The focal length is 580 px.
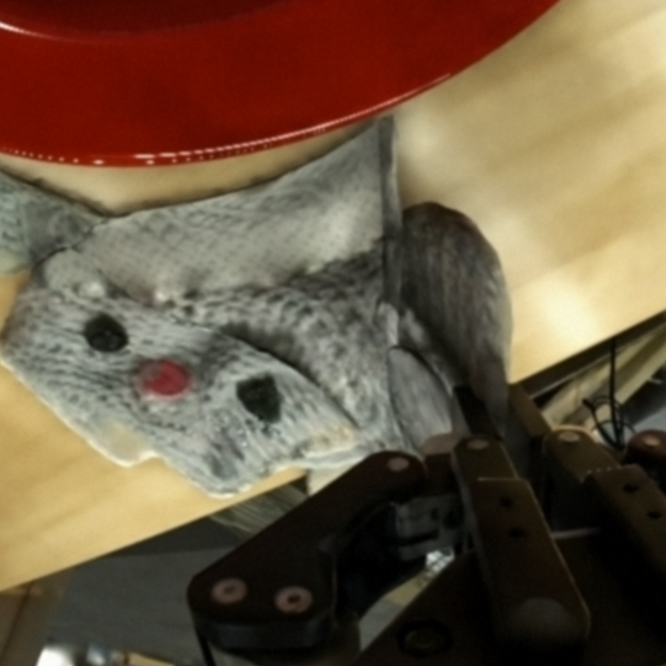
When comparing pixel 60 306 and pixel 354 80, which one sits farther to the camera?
pixel 60 306

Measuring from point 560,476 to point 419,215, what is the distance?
0.09 metres

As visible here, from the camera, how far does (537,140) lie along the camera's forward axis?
0.17 m

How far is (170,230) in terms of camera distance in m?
0.18

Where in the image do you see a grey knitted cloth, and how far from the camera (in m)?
(340, 319), 0.207 m

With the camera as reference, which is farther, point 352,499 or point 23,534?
point 23,534

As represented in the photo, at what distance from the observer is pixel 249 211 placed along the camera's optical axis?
0.18 m

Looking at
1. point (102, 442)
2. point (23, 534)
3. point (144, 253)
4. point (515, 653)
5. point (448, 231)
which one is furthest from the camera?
point (23, 534)

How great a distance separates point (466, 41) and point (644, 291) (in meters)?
0.14

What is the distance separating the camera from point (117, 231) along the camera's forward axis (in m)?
0.18

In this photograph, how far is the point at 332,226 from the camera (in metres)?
0.19

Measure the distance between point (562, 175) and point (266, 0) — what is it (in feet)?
0.37

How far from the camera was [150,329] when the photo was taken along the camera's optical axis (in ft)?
0.69

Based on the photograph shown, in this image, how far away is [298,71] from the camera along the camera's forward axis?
5.45 inches

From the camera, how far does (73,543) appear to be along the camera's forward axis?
0.33 metres

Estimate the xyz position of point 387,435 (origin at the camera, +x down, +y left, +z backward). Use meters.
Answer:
(0.045, -0.024, -0.249)

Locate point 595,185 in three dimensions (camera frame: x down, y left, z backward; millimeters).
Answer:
(-53, -91, -185)
